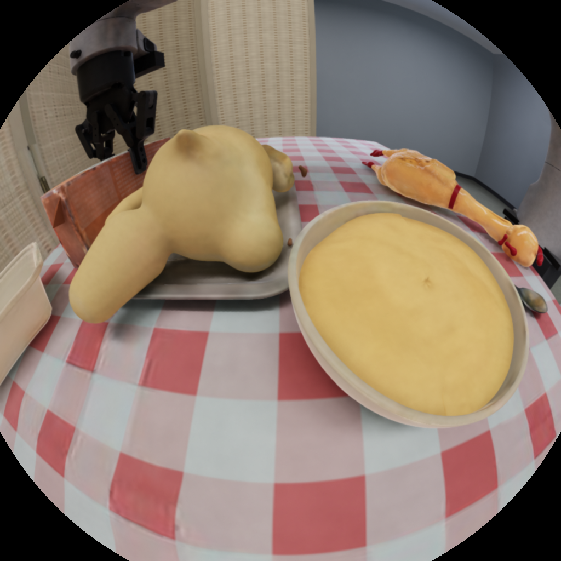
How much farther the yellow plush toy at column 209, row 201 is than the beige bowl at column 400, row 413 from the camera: 69mm.
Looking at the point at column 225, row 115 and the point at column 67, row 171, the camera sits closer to the point at column 67, row 171.
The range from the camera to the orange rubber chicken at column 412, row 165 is 204mm.
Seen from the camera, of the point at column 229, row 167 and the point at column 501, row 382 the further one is the point at column 229, row 167.
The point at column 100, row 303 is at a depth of 91mm.
